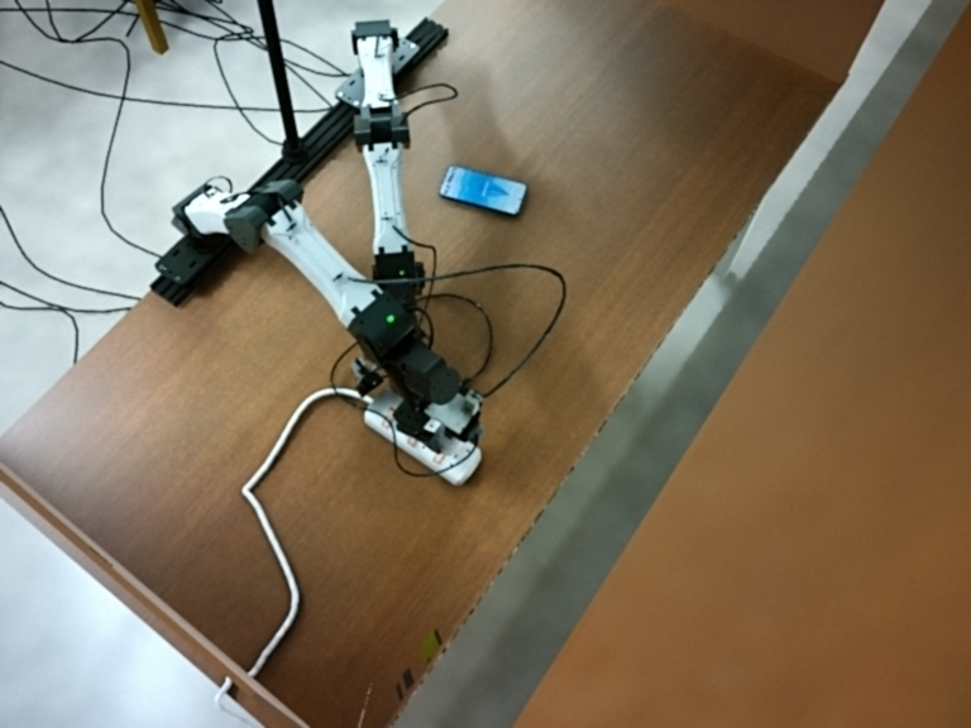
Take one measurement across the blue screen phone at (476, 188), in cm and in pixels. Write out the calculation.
Real span: about 15.9 cm
Edges: (443, 180), (523, 201)
Apparent span = sqrt((523 - 443)^2 + (201 - 180)^2) = 83 px
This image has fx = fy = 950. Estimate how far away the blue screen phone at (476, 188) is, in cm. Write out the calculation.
Depth = focal length * real span / apparent span = 950 * 15.9 / 83 = 182.0 cm
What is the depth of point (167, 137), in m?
2.806
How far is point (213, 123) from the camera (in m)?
2.834
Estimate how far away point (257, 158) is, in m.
2.781
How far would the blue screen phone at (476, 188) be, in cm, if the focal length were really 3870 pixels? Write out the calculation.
Depth = focal length * real span / apparent span = 3870 * 15.9 / 83 = 741.4 cm
